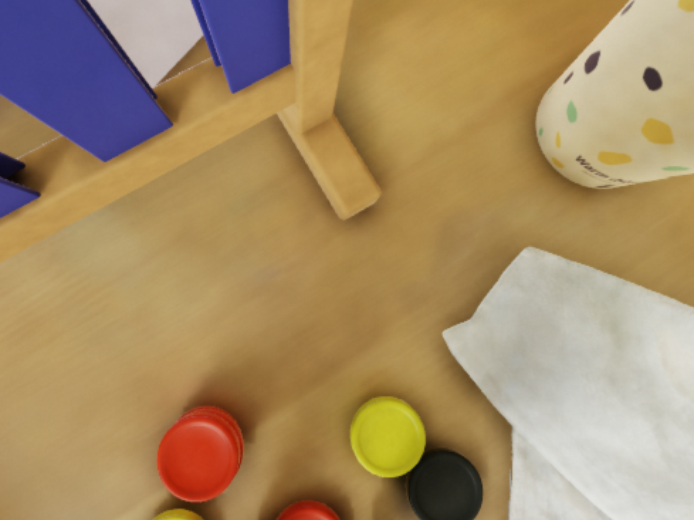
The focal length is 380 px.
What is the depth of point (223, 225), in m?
0.177
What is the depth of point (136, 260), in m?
0.174
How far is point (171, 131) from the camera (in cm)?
11.7
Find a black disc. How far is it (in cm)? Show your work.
Location: (439, 475)
Endpoints: (406, 489), (482, 489)
Size in the image = 482 - 406 = 76 px
Real size ~ 3.2 cm
Depth = focal length * real size / size in the image = 380 * 3.2 / 76 = 16.0 cm
